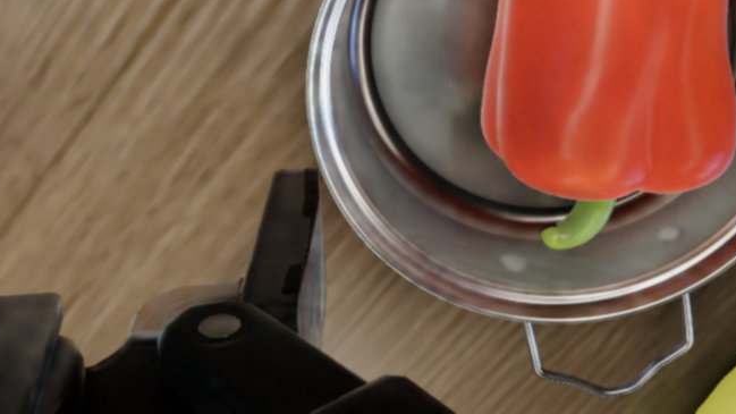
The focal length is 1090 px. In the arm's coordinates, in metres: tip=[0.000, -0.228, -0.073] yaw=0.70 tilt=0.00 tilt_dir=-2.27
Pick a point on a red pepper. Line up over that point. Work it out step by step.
Red pepper: at (640, 108)
Spot straight below the gripper: (586, 118)
Gap right in the image ≈ 0.009 m
Gap up in the image ≈ 0.001 m
Image right, in the arm's axes = (cos(yaw), sin(yaw)) = (cos(0.70), sin(0.70)) = (0.765, 0.644)
Image up, in the arm's axes = (-sin(yaw), cos(yaw)) = (-0.644, 0.765)
Move = gap right × image right + gap up × image up = 0.009 × (0.765, 0.644) + 0.001 × (-0.644, 0.765) = (0.006, 0.007) m
New position = tip + move = (0.000, -0.228) + (0.006, 0.007) = (0.006, -0.221) m
Length of the move = √(0.006² + 0.007²) = 0.009 m
Lined up before the move (within 0.02 m)? 0.009 < 0.02, so yes
